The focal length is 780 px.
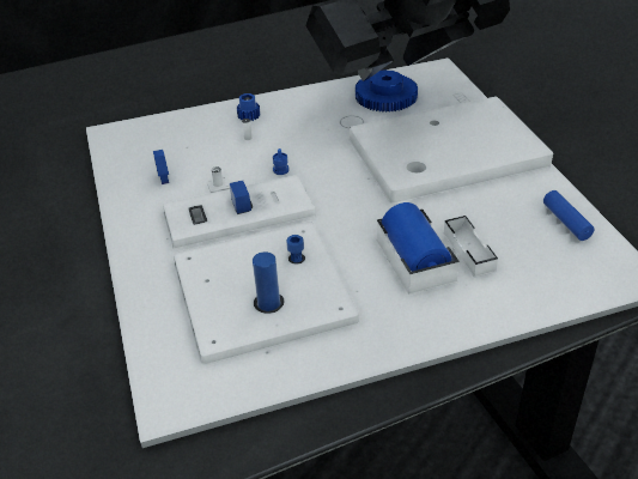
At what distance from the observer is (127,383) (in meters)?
0.521

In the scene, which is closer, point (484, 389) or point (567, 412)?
point (567, 412)

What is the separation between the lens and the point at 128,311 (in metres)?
0.564

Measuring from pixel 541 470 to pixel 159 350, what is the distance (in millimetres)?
925

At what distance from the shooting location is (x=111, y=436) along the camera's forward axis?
489mm

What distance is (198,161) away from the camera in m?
0.708

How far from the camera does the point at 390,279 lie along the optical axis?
578 millimetres

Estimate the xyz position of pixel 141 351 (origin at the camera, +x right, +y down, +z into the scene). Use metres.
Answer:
(-0.121, 0.076, 0.534)

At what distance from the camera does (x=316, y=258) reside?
586mm

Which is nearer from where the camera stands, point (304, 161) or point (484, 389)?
point (304, 161)

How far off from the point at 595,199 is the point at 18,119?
1.832 ft

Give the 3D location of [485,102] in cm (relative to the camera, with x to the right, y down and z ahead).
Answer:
(15.8, -13.0, 73.9)

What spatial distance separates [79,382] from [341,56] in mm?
326

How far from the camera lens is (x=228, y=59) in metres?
0.870

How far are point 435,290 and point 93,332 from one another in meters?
0.247

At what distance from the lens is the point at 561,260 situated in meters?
0.586

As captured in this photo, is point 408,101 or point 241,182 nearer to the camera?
point 241,182
